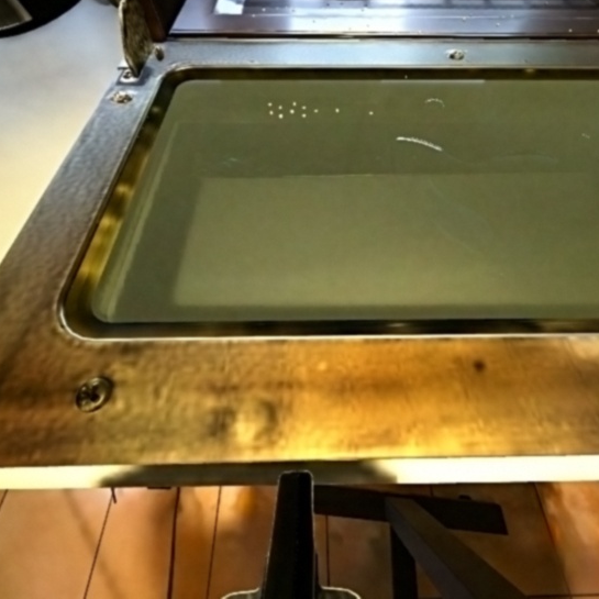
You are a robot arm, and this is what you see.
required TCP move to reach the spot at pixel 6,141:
left: 257mm, up: 159mm and forward: 167mm
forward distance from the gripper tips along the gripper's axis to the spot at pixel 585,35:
105mm
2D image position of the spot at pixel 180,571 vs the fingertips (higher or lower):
lower
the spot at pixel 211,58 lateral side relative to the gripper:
left
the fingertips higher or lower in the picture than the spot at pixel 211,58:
lower
